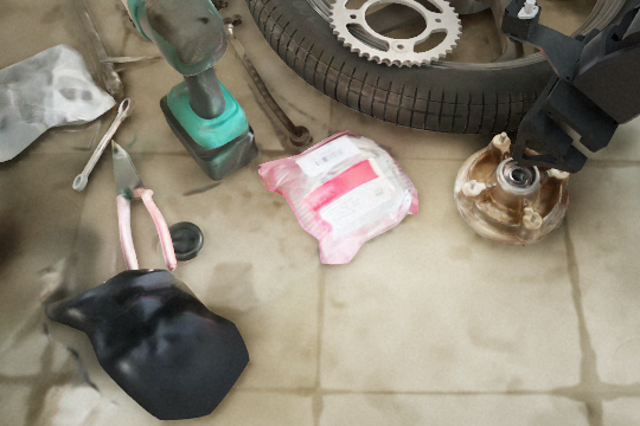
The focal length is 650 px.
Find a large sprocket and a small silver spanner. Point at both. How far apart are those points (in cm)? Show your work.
Large sprocket: pixel (343, 14), depth ≈ 79.8 cm
Small silver spanner: pixel (128, 102), depth ≈ 80.4 cm
Gap across the image ≈ 28.8 cm
Depth gap = 80.4 − 79.8 = 0.6 cm
Distance = √(gap across the image² + depth gap²) = √(28.8² + 0.6²) = 28.8 cm
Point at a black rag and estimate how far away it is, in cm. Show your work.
Position in the image: (128, 339)
Edge pixels: (102, 282), (222, 399)
Apparent size = √((222 − 102)² + (399 − 282)²) = 168 px
Physical size ≈ 17.6 cm
Distance = focal length × physical size / apparent size = 650 × 17.6 / 168 = 68.1 cm
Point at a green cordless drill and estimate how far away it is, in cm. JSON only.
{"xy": [200, 123], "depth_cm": 70.8}
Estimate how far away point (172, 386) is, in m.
0.634
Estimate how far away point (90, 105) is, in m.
0.797
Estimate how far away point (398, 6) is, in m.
0.852
